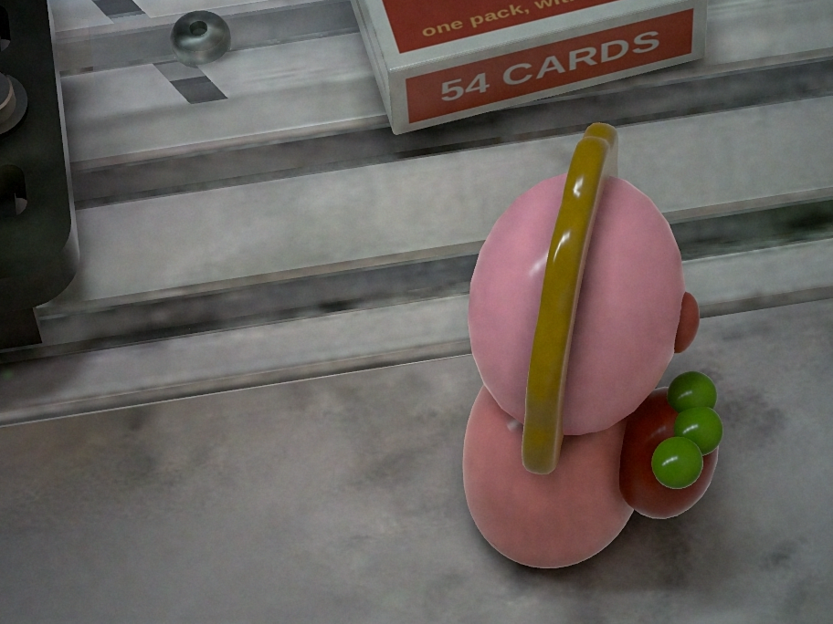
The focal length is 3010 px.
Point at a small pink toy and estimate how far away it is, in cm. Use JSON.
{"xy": [609, 318], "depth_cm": 45.7}
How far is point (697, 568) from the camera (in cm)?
48.8
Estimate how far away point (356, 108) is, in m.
0.542
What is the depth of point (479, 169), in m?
0.533
